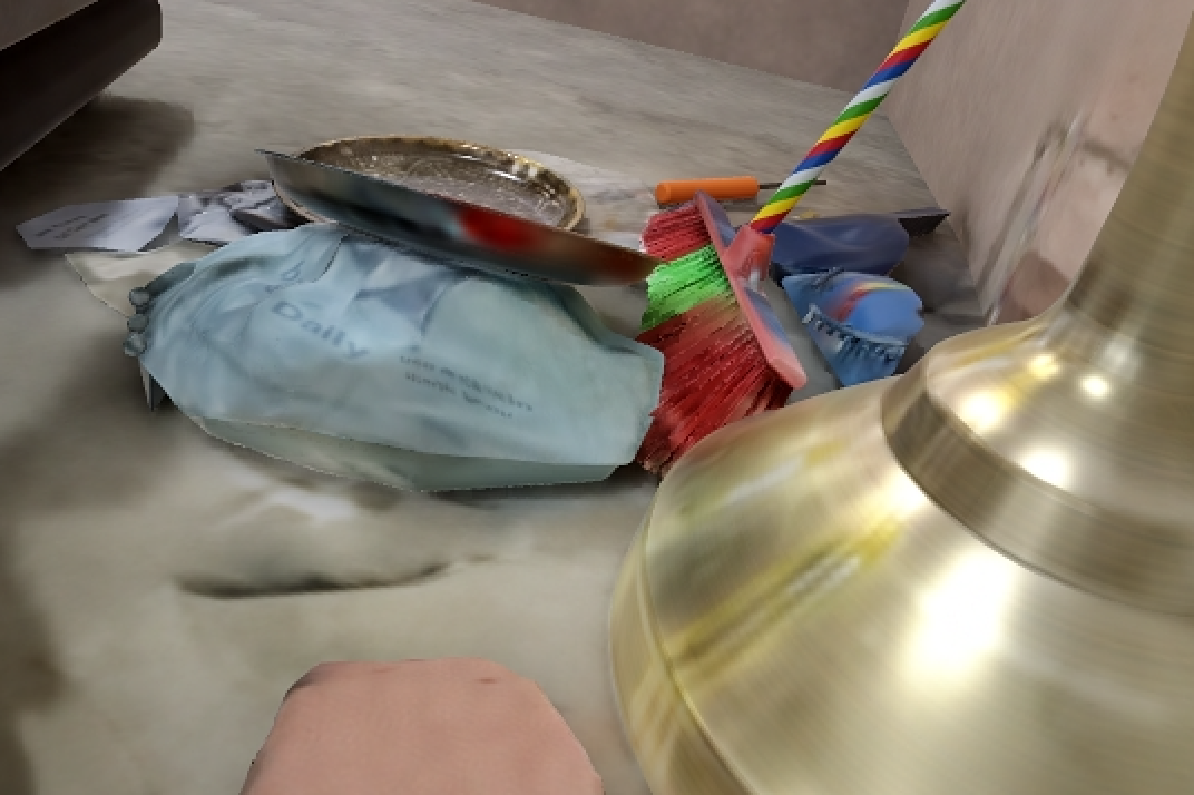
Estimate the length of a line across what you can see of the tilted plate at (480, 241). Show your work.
True size ≈ 22.3 cm
Edge pixels: (272, 178), (643, 279)
Apparent size = √((643 − 272)² + (279 − 178)²) = 385 px
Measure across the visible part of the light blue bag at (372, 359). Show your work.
True size ≈ 28.6 cm
Edge pixels: (151, 298), (645, 434)
Apparent size = √((645 − 151)² + (434 − 298)²) = 512 px
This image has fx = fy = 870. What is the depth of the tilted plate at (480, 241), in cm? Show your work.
Distance from the camera = focal length × true size ÷ apparent size = 870 × 22.3 ÷ 385 = 50.4 cm
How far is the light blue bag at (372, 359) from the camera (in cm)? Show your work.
Distance from the camera = focal length × true size ÷ apparent size = 870 × 28.6 ÷ 512 = 48.6 cm
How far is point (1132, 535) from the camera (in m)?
0.308
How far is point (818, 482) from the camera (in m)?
0.374
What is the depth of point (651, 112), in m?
1.361
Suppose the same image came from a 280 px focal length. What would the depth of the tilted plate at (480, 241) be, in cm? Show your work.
Distance from the camera = focal length × true size ÷ apparent size = 280 × 22.3 ÷ 385 = 16.2 cm
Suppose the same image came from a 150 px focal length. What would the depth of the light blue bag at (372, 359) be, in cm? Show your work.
Distance from the camera = focal length × true size ÷ apparent size = 150 × 28.6 ÷ 512 = 8.4 cm
